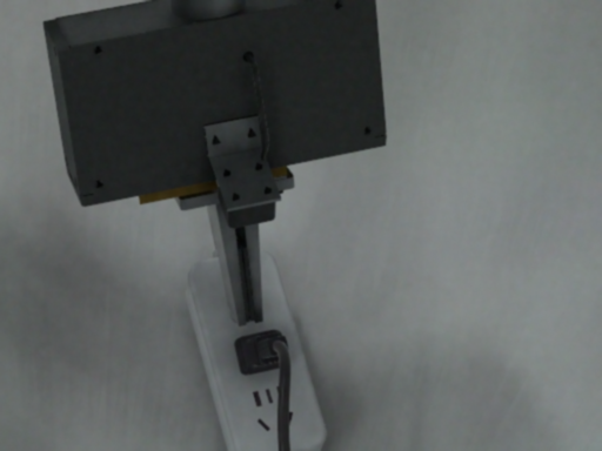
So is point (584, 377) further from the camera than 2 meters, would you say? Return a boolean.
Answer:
False
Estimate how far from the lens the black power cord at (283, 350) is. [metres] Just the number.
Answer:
0.998
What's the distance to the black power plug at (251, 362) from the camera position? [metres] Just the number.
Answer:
1.037
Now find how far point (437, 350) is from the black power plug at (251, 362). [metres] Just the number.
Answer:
0.120
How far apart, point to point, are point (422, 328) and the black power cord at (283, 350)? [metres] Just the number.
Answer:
0.132
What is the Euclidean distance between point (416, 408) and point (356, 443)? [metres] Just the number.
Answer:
0.039
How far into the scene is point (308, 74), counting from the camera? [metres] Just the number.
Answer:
0.978
